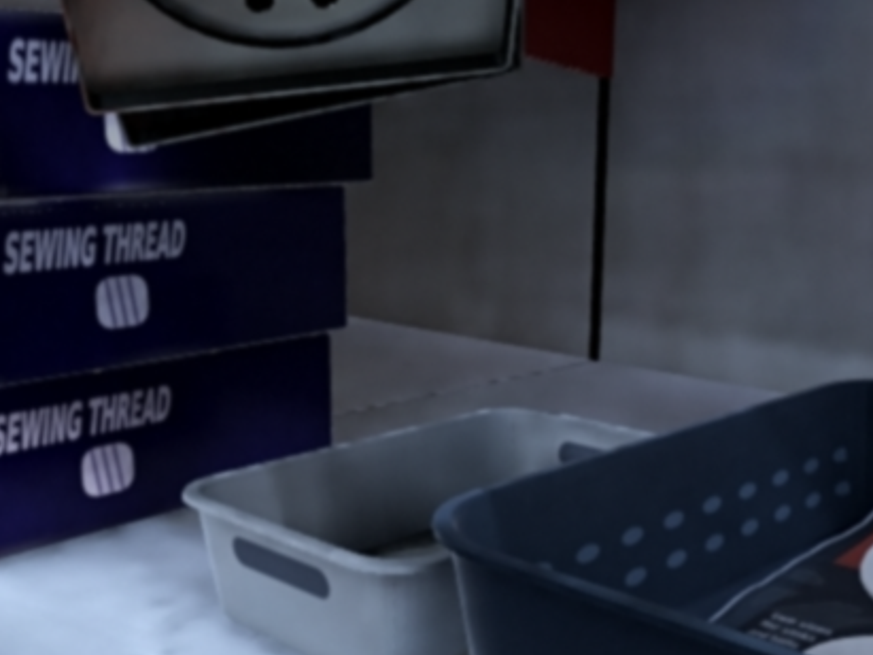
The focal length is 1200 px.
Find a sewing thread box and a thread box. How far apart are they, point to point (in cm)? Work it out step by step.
Sewing thread box: at (168, 434), depth ≈ 57.2 cm
Thread box: at (147, 269), depth ≈ 54.6 cm
Difference across the image ≈ 7.5 cm
Depth difference = 57.2 - 54.6 = 2.6 cm
Total distance = sqrt(difference across the image^2 + depth difference^2) = sqrt(7.5^2 + 2.6^2) = 7.9 cm
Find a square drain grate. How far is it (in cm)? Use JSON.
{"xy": [130, 64], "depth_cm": 26.7}
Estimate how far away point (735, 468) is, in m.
0.479
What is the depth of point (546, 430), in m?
0.559
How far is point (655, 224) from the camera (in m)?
0.889
